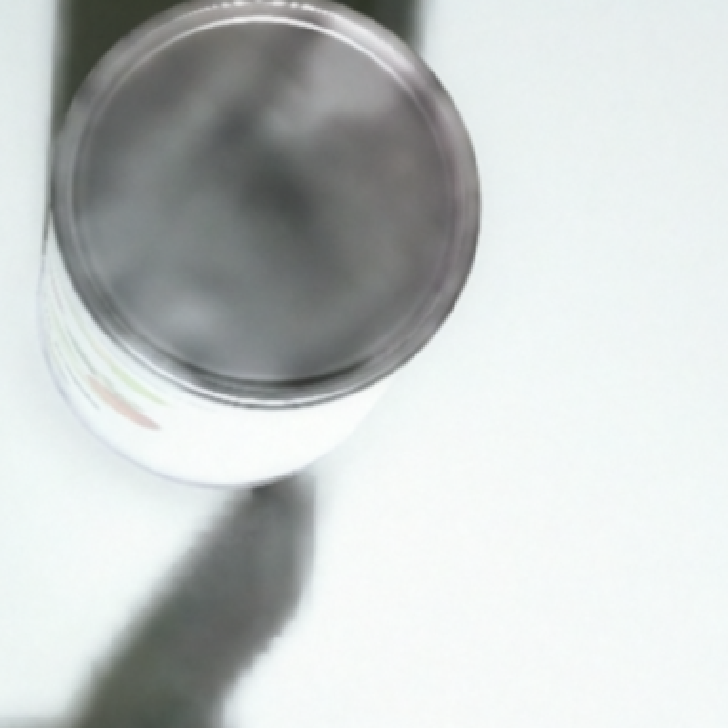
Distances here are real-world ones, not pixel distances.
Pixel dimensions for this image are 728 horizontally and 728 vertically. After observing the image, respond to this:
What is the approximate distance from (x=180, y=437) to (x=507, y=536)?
62 mm

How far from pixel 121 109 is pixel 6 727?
0.346 ft

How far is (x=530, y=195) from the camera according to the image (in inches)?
22.85

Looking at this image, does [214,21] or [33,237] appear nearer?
[214,21]

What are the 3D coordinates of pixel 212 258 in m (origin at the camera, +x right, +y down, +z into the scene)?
(-0.015, -0.010, 0.485)

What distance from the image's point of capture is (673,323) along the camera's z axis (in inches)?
22.83

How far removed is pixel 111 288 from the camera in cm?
48.5

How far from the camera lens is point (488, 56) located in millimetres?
582

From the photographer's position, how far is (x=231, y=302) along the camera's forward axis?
48.5 centimetres

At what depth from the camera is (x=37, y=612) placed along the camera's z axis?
1.870 feet

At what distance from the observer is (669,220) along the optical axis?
22.89 inches

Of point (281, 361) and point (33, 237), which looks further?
point (33, 237)

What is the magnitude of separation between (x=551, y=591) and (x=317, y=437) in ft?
0.181

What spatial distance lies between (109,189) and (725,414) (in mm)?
117

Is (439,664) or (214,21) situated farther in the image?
(439,664)

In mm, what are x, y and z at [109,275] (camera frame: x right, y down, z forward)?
(-25, -9, 485)

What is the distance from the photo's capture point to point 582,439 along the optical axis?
0.578 meters
